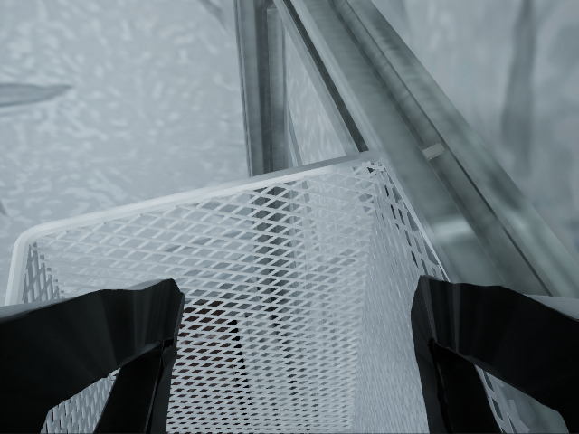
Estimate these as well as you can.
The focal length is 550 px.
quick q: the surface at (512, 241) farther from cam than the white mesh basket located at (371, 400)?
nope
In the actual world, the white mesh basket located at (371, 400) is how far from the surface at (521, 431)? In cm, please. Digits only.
12.2
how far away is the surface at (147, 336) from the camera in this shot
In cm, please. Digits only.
8.3
